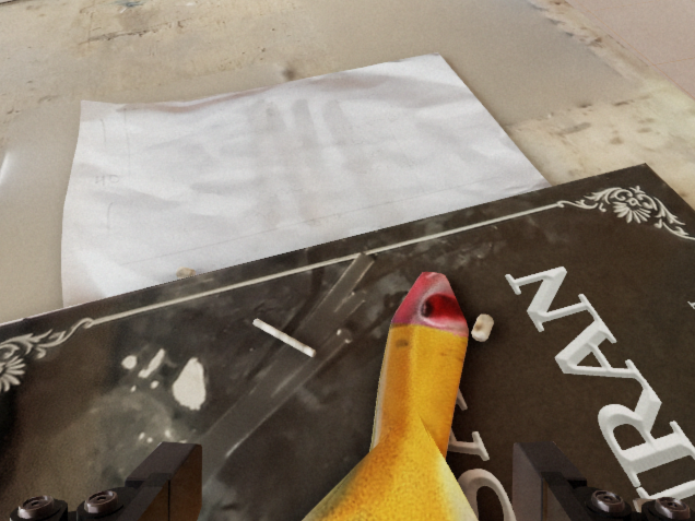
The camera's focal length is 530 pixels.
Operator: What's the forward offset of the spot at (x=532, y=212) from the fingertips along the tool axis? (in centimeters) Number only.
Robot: 19.5
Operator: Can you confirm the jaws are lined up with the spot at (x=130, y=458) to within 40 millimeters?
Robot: No
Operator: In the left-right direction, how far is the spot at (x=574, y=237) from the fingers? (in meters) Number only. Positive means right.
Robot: 0.118
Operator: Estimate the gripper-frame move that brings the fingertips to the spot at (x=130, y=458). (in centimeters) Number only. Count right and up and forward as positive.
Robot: -9.7, -4.4, 10.4
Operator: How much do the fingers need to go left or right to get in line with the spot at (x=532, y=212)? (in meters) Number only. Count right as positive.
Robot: 0.099
